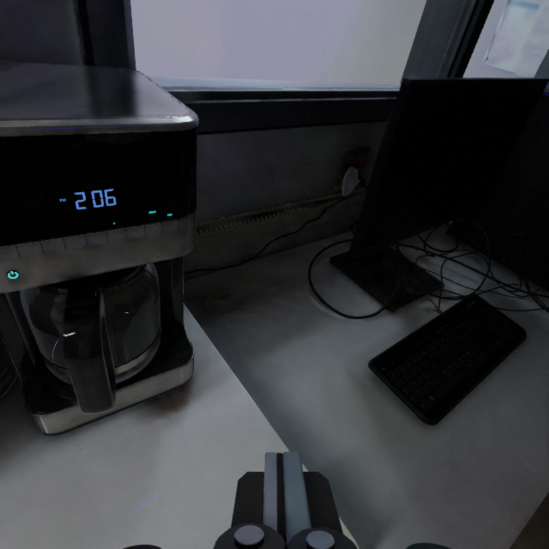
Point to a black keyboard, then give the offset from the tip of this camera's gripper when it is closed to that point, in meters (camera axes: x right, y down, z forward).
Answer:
(433,352), offset (0.345, 0.108, 0.685)

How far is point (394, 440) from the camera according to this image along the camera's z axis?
638 mm

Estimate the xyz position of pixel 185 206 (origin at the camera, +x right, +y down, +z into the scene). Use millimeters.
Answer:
(-84, -64, 342)

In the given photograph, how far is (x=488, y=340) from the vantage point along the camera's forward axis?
851 mm

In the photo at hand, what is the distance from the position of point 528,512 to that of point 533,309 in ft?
2.004

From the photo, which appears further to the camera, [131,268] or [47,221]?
[131,268]

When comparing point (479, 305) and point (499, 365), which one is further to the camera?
point (479, 305)

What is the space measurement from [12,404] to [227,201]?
568 millimetres

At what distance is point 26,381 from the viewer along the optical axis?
0.428m

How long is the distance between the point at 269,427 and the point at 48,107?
423 mm

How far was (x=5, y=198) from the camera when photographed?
10.16 inches

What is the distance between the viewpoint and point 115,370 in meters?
0.424

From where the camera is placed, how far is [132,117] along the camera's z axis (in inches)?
11.01

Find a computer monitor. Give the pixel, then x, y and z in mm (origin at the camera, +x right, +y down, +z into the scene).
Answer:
[425, 139], at (274, -246, 661)

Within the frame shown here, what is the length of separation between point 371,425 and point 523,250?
82.7 centimetres

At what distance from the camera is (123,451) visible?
1.416ft

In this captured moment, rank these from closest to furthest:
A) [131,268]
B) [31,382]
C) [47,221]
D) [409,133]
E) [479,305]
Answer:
1. [47,221]
2. [131,268]
3. [31,382]
4. [409,133]
5. [479,305]

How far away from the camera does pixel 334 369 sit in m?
0.744

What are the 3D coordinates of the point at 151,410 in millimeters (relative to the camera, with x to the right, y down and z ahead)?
(-162, 179, 477)
